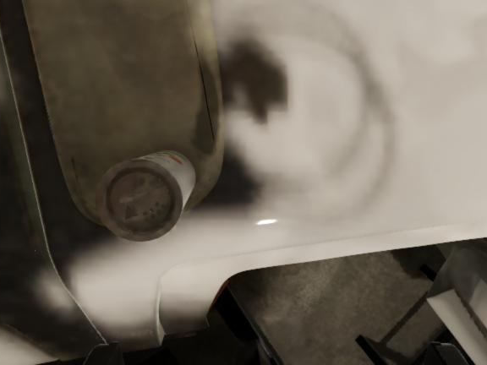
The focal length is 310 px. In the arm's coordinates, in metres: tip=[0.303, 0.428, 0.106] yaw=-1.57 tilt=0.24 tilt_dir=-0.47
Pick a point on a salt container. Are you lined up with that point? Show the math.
Salt container: pixel (127, 189)
Where the gripper would land: (241, 211)
Offset right in the image ≈ -0.063 m
Offset up in the image ≈ 0.036 m
Image right, in the arm's axes = (cos(yaw), sin(yaw)) = (cos(-1.57), sin(-1.57)) = (0.001, -1.000)
Image up, in the arm's axes = (-sin(yaw), cos(yaw)) = (1.000, 0.001)
Move = offset right * image right + offset up * image up = -0.063 * (0.001, -1.000) + 0.036 * (1.000, 0.001) = (0.036, 0.063) m
Goal = tip + move = (0.303, 0.428) + (0.036, 0.063) = (0.339, 0.491) m
Distance to move = sqrt(0.036^2 + 0.063^2) = 0.073 m
Lined up (within 0.02 m)? 0.073 >= 0.02, so no
